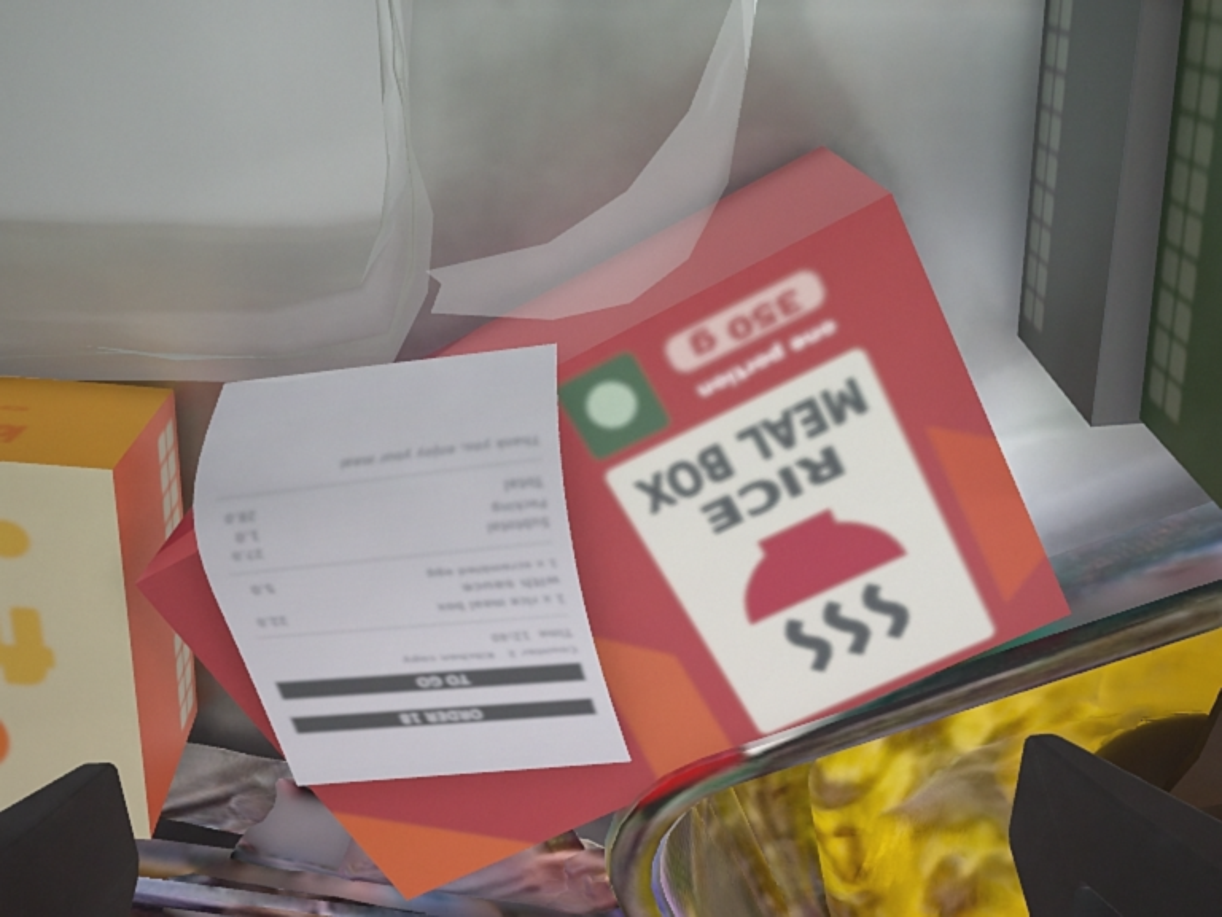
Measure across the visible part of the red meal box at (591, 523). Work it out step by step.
Physical size ≈ 17.7 cm
Edge pixels: (219, 683), (964, 364)
Apparent size = √((964 − 219)² + (683 − 364)²) = 810 px
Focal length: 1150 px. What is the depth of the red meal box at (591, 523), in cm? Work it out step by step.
Distance = focal length × physical size ÷ apparent size = 1150 × 17.7 ÷ 810 = 25.1 cm
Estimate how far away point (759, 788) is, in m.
0.357
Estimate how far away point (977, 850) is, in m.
0.362
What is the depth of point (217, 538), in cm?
23.8
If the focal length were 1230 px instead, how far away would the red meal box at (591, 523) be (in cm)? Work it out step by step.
Distance = focal length × physical size ÷ apparent size = 1230 × 17.7 ÷ 810 = 26.9 cm
